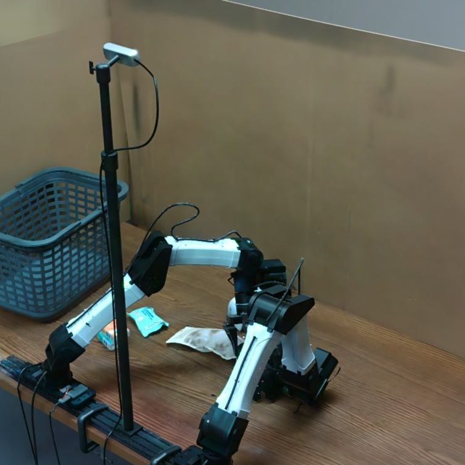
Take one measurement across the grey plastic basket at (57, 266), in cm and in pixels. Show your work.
True size: about 40.1 cm
Opposite edges: (22, 180), (71, 306)
Size in the image = sqrt((71 - 22)^2 + (306 - 180)^2) = 135 px
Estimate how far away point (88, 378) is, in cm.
254.0
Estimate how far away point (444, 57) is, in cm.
228.5
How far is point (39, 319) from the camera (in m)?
2.755
